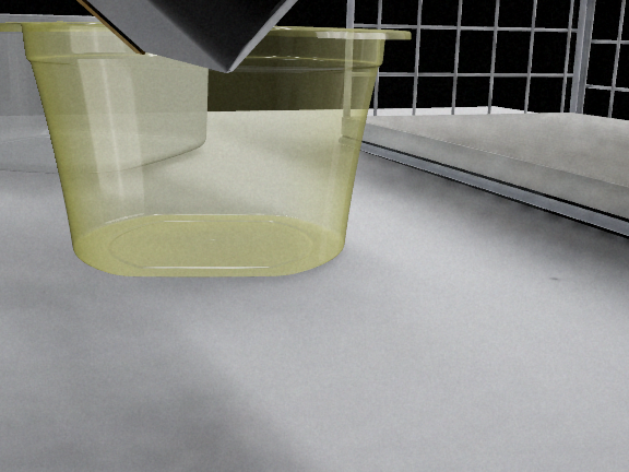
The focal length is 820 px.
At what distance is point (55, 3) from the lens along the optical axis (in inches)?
45.88

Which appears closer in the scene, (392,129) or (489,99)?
(392,129)

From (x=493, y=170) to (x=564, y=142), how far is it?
0.05 metres

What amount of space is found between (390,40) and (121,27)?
1.36 meters

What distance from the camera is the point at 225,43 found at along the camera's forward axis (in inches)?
2.39

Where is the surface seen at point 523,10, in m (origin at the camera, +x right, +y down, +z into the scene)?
(0.390, -0.420, 1.525)

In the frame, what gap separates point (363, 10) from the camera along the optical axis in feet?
4.41

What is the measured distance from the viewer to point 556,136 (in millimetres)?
365

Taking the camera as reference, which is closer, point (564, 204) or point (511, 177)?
point (564, 204)

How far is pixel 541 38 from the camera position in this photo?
1549 millimetres

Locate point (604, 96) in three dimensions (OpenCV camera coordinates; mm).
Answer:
(549, -264, 1547)

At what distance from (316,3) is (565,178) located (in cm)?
113.6

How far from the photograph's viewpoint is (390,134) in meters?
0.38

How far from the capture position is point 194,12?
0.06m

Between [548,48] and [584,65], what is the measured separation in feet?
3.58

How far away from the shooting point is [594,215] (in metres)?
0.26

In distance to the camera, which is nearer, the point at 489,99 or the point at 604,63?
the point at 489,99
